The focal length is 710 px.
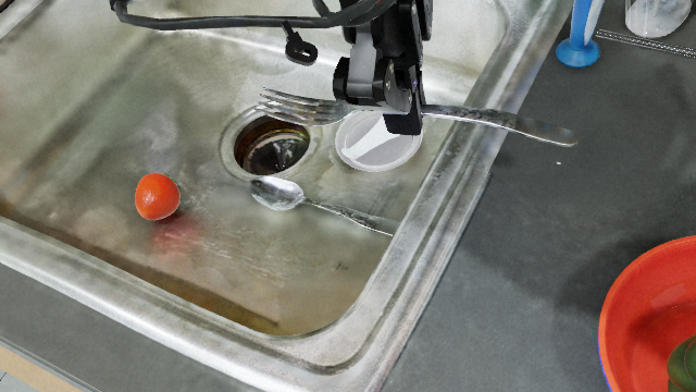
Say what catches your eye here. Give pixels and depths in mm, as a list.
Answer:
- fork (552, 137): 416 mm
- spoon (276, 196): 712 mm
- red fruit (157, 203): 690 mm

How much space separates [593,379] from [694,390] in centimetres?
7.3

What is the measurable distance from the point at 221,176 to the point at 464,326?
0.369 metres

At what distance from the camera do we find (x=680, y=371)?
14.05 inches

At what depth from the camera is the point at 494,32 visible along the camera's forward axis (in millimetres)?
648

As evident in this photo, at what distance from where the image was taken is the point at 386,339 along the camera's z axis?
1.501ft

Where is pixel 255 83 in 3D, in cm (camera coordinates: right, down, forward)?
(-10.7, -12.9, 82.0)

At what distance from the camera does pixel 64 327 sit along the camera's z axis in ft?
1.682

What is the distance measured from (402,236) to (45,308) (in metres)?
0.268

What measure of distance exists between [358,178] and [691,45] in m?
0.314

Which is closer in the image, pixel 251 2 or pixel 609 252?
pixel 609 252

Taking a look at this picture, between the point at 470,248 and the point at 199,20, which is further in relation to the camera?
the point at 470,248

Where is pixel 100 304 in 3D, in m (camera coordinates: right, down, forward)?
(-0.178, 0.078, 0.513)

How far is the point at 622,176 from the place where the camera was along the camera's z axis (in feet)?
1.650

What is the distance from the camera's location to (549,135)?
0.417 metres

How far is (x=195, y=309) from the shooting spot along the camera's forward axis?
49.9 cm

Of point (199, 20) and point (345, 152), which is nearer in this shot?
point (199, 20)

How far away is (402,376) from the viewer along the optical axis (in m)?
0.446
